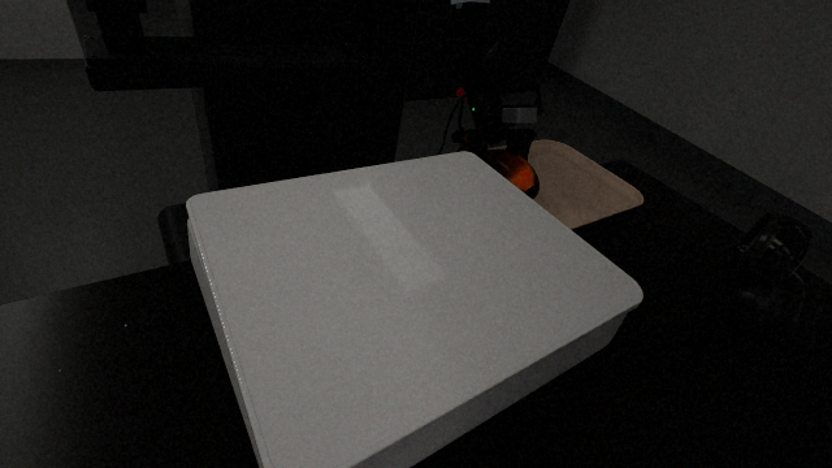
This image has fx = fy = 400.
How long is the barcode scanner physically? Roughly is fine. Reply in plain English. Based on the photo, the length of the barcode scanner is estimated at 16 cm.
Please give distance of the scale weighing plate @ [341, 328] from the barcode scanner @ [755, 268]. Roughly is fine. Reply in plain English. Between the scale weighing plate @ [341, 328] and the barcode scanner @ [755, 268], the distance is 49 cm.
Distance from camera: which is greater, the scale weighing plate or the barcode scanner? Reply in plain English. Checking the scale weighing plate against the barcode scanner, the farther from the camera turns out to be the barcode scanner.
